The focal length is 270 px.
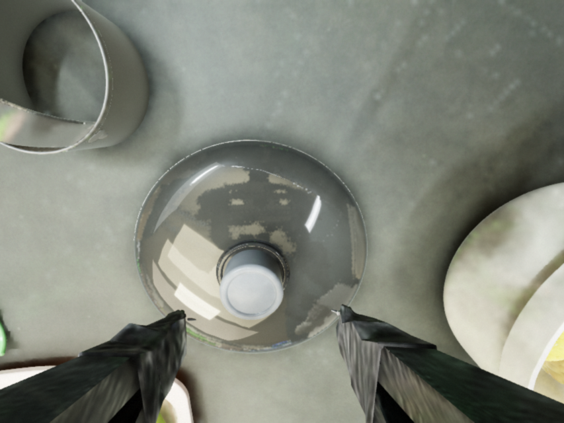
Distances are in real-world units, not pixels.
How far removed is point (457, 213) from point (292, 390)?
140mm

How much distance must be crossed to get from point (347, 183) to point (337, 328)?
0.220 ft

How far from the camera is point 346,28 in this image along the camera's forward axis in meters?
0.109

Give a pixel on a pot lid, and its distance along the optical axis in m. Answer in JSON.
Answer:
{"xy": [254, 269], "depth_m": 0.103}

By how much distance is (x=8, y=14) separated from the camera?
0.291 feet

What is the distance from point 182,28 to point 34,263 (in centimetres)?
13.6

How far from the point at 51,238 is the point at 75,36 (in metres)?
0.093

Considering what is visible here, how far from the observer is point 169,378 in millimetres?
72

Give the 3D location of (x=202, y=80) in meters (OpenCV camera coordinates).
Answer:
(-0.034, -0.056, 0.111)

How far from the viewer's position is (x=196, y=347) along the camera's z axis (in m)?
0.152

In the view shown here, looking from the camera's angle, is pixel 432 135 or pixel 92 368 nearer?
pixel 92 368

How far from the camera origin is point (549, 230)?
4.10 inches

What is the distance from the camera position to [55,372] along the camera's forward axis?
48mm

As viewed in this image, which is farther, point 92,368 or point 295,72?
point 295,72

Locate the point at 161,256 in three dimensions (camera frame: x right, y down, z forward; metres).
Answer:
(-0.056, 0.021, 0.119)

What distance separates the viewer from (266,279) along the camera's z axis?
10.5 cm

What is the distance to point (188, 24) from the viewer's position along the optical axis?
0.104m
